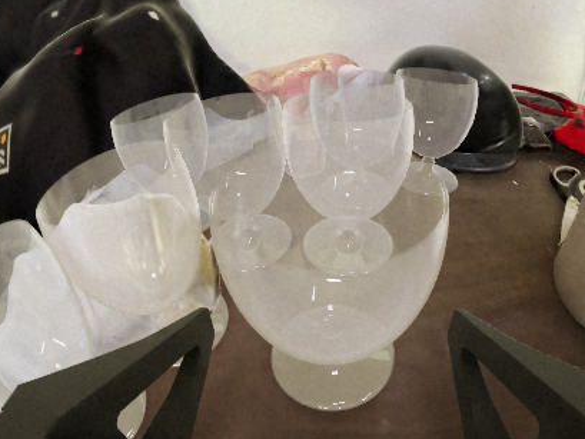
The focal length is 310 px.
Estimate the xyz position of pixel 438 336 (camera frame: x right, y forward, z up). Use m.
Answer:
(0.082, 0.153, -0.068)

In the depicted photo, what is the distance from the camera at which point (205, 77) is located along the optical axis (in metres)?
0.36

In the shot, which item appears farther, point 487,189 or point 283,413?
point 487,189

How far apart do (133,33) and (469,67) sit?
37.4cm

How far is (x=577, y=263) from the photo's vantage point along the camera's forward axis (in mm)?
135

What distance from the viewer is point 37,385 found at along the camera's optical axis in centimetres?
4.5

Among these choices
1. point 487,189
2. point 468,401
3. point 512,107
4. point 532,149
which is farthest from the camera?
point 532,149

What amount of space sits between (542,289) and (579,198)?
0.15 metres

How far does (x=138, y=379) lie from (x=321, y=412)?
0.10 m

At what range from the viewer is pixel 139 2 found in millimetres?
248

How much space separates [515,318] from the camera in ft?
0.49

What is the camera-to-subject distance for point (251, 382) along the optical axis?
0.15 m

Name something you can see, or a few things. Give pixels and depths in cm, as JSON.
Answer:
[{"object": "clear goblet", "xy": [332, 279], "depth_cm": 6.4}]

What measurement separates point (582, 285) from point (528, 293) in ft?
0.13

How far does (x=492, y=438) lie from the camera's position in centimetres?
6.5

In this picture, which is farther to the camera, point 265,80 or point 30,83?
point 265,80

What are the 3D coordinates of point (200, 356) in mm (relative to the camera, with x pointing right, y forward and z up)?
(-33, 100, -49)

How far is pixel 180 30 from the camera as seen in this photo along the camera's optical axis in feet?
0.97
